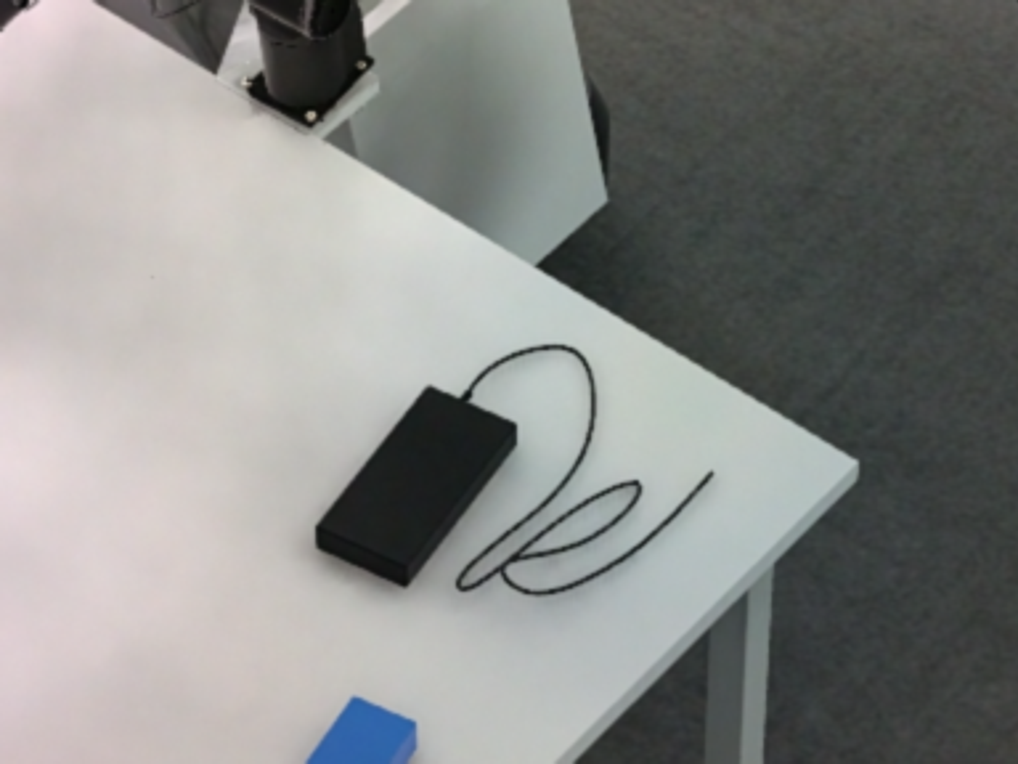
In reality, the laptop charger at (x=412, y=508) is 0.1 metres wide.
